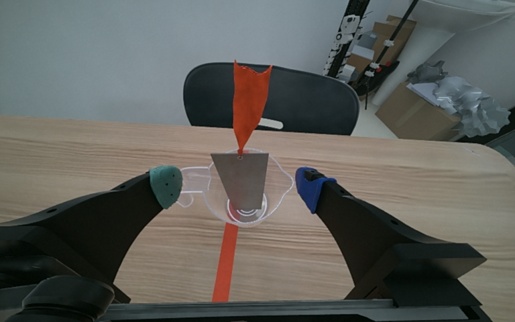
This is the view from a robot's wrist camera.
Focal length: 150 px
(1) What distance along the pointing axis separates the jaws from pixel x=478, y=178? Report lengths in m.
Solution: 0.113 metres
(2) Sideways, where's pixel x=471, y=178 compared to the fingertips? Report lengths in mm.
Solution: Right 404 millimetres
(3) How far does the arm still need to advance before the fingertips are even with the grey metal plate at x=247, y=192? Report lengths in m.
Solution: 0.031 metres
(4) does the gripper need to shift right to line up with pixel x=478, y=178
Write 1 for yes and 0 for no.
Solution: 1
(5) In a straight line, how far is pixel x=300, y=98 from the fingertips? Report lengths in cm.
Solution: 33.9 centimetres
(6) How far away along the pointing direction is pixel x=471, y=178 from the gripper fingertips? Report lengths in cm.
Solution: 11.1 centimetres
